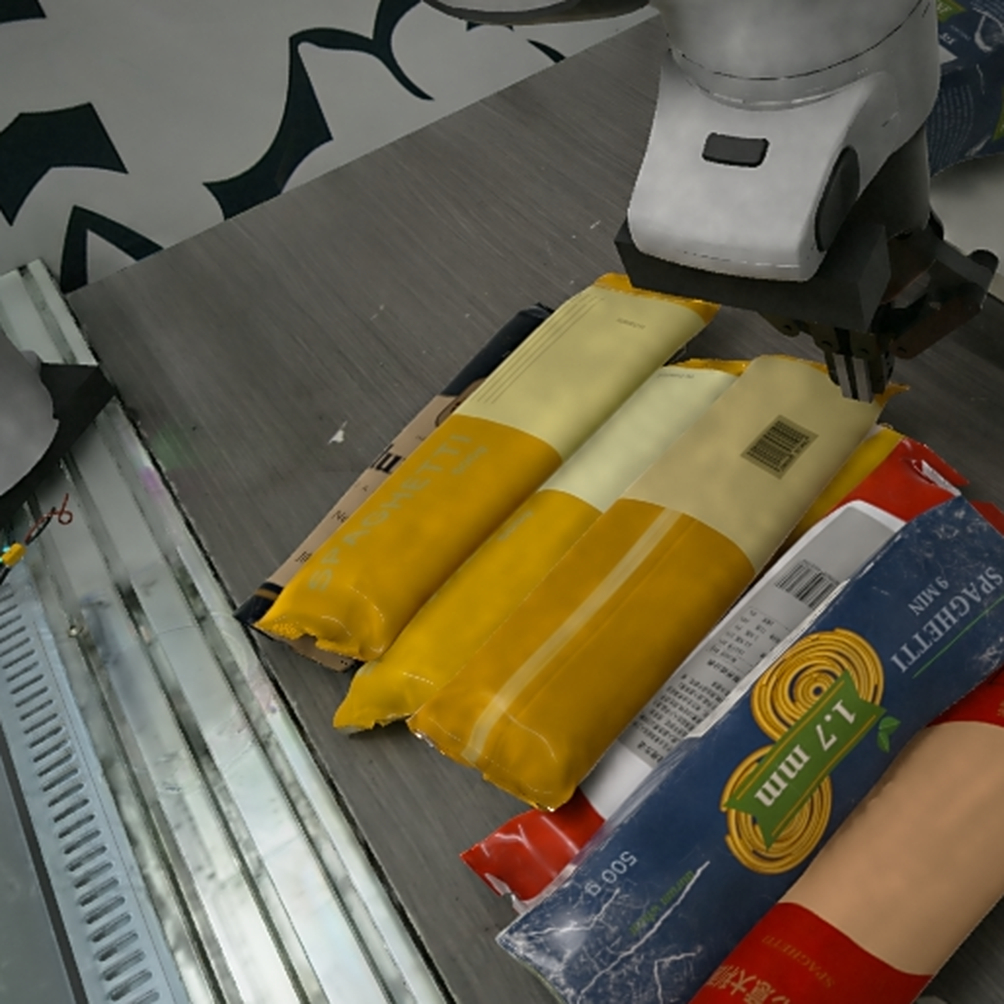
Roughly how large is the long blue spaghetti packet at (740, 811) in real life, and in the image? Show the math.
Physical size ≈ 26.5 cm
Edges: (559, 1003), (1002, 536)
Apparent size = √((1002 - 559)² + (1003 - 536)²) = 644 px
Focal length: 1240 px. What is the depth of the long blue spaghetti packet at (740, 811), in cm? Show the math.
Distance = focal length × physical size / apparent size = 1240 × 26.5 / 644 = 51.0 cm
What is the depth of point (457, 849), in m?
0.54
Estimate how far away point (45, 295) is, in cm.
94.1
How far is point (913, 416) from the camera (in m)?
0.68
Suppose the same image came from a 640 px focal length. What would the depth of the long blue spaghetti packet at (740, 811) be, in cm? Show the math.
Distance = focal length × physical size / apparent size = 640 × 26.5 / 644 = 26.3 cm
